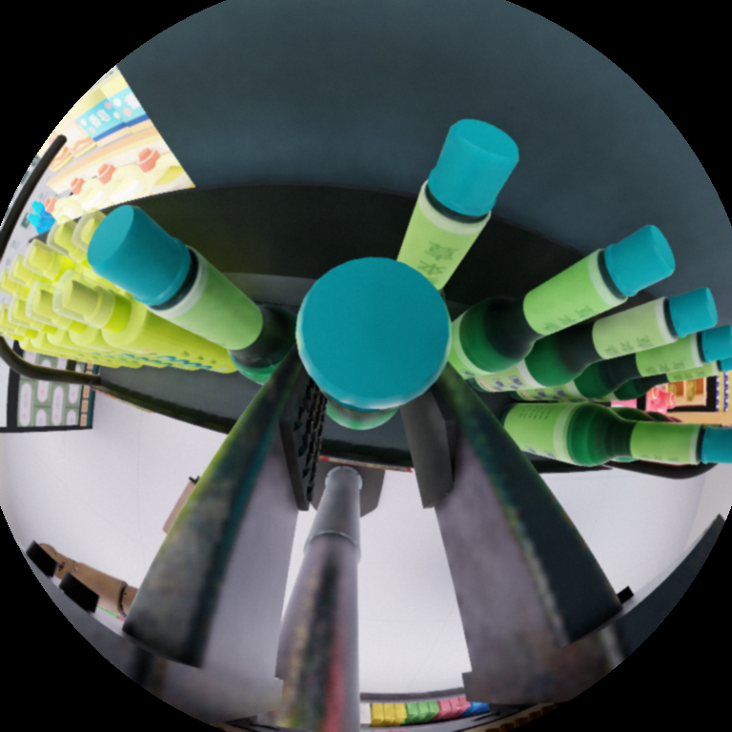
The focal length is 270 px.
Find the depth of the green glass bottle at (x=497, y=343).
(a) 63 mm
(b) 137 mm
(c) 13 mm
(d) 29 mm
b
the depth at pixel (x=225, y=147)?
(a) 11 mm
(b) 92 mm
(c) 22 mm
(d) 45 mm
b
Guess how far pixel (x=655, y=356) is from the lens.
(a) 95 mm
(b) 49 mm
a
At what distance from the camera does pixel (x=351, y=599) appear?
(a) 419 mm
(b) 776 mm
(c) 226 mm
a
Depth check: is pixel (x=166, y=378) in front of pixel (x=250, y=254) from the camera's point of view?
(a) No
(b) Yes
a
